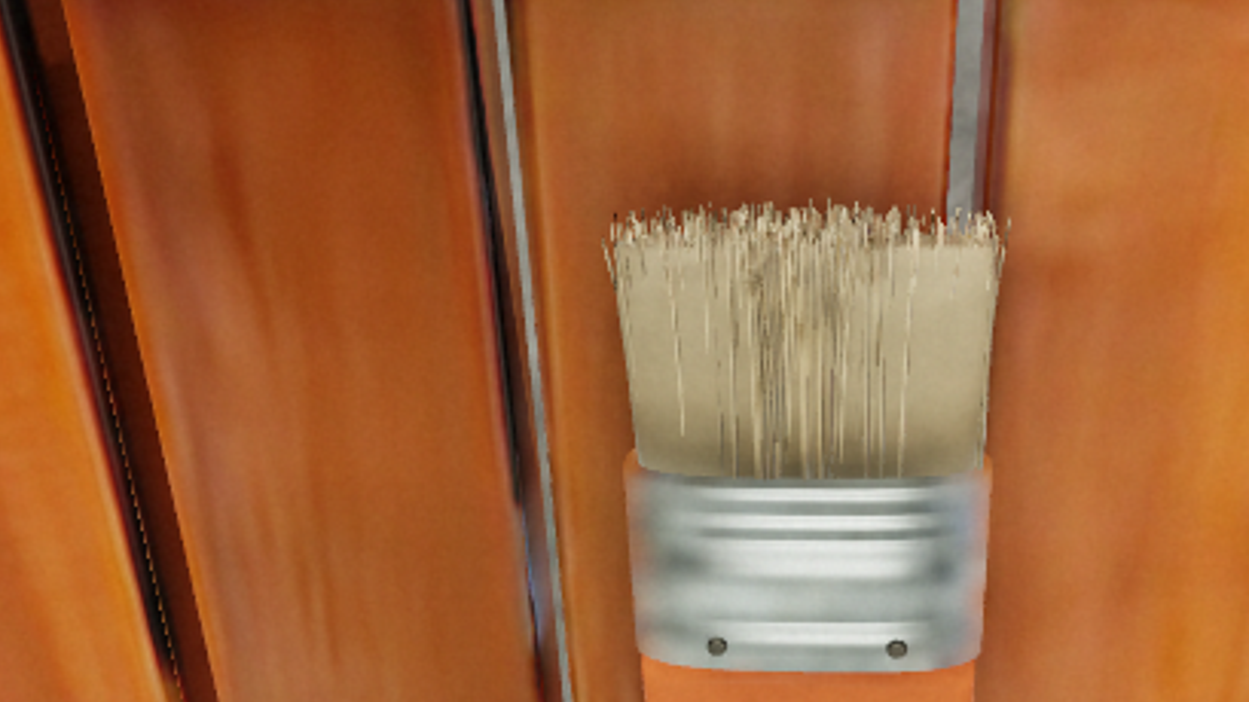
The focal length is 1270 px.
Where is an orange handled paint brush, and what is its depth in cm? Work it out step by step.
Position in the image: (768, 563)
Edge pixels: (626, 492), (989, 492)
Size in the image = 989 - 626 = 363 px
Real size ≈ 3.5 cm
Depth = focal length * real size / size in the image = 1270 * 3.5 / 363 = 12.2 cm
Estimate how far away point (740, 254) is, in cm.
11.2
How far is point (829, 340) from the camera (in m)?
0.113
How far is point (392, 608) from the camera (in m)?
0.142
